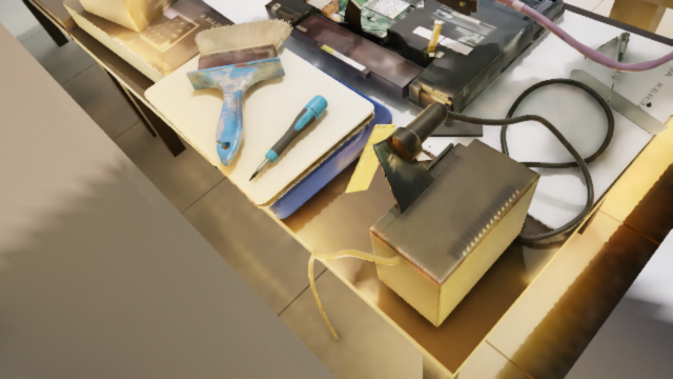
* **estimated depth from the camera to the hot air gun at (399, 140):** 360 mm
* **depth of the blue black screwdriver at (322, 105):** 472 mm
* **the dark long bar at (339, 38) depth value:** 592 mm
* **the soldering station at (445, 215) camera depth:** 345 mm
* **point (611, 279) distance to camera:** 691 mm
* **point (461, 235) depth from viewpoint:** 334 mm
